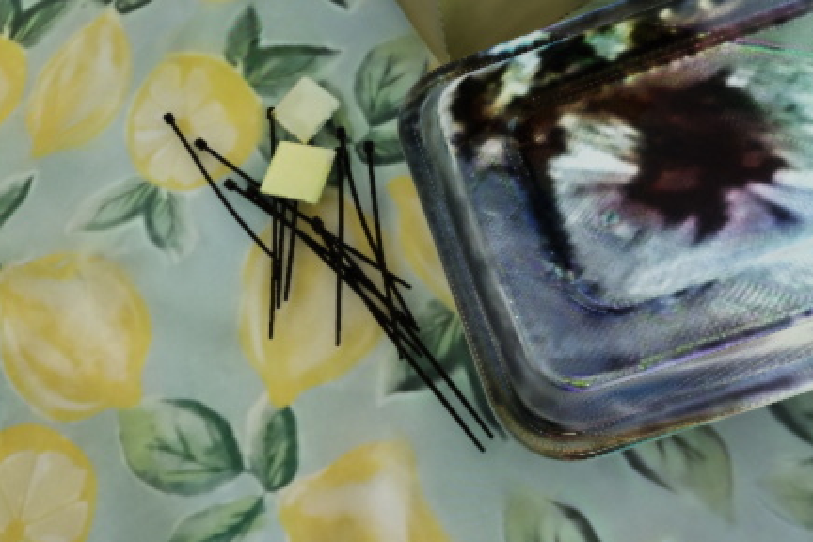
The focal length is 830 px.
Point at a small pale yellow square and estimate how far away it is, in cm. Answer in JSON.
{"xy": [290, 181], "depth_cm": 35.7}
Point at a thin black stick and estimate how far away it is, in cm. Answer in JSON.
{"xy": [382, 262], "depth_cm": 33.4}
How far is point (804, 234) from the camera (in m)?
0.255
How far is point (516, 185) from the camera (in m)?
0.280
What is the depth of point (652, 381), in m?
0.248
